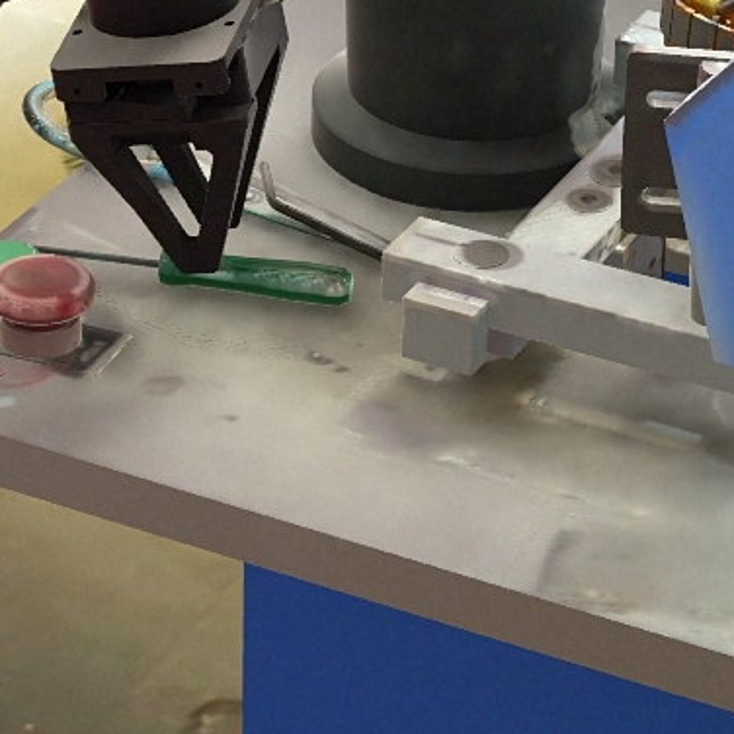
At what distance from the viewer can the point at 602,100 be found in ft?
6.073

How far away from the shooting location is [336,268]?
5.752 ft

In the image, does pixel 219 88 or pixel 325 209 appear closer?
pixel 219 88

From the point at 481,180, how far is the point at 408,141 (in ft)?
0.109

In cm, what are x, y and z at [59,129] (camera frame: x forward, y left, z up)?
(185.9, 12.2, 9.4)

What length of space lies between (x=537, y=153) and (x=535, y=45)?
4.4 cm

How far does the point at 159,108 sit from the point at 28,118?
0.190 m

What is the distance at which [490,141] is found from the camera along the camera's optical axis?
181.9 cm

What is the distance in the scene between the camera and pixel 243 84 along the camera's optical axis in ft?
5.541

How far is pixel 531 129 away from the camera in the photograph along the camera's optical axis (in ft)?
5.975

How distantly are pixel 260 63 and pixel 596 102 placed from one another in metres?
0.187

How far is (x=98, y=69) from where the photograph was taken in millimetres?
1672

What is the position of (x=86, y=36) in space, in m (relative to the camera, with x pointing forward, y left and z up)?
(1.698, 0.101, 0.119)

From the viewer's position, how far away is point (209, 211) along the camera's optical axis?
5.653ft

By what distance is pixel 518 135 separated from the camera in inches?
71.66

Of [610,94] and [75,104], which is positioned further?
[610,94]
